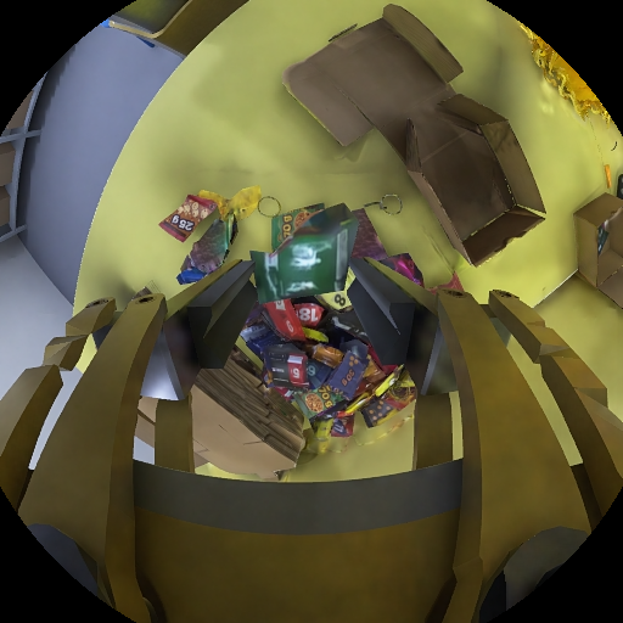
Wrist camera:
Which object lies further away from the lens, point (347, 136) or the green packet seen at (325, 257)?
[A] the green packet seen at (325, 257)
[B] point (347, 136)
[B] point (347, 136)
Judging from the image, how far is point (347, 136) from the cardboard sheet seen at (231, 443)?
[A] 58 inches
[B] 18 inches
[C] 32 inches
[B] 18 inches
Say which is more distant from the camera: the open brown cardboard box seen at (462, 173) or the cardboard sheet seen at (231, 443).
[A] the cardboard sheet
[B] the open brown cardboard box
[A] the cardboard sheet
